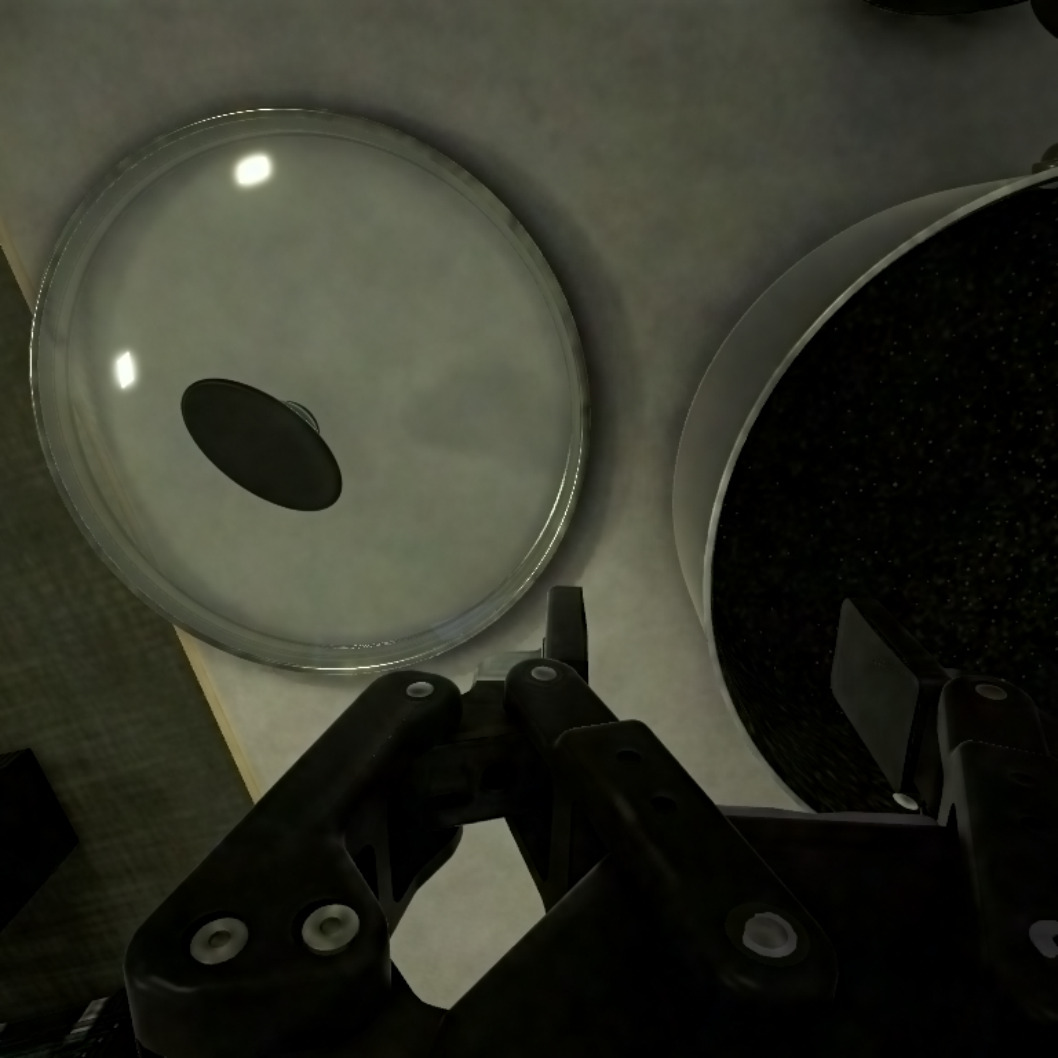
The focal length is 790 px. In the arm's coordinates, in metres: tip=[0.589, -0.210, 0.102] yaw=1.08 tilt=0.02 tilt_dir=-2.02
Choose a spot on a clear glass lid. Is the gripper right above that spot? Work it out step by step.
Clear glass lid: pixel (324, 346)
Spot straight below the gripper: (644, 450)
Offset right in the picture ≈ -0.125 m
Offset up in the picture ≈ 0.043 m
Picture right, in the arm's axes = (cos(yaw), sin(yaw)) = (cos(1.08), sin(1.08)) = (0.471, 0.882)
Picture up, in the arm's axes = (-sin(yaw), cos(yaw)) = (-0.882, 0.471)
Move = offset right × picture right + offset up × picture up = -0.125 × (0.471, 0.882) + 0.043 × (-0.882, 0.471) = (-0.097, -0.090) m
New position = tip + move = (0.589, -0.210) + (-0.097, -0.090) = (0.492, -0.300) m
Distance to move = √((-0.097)² + (-0.090)²) = 0.132 m
Lined up (within 0.02 m)? 0.132 ≥ 0.02, so no
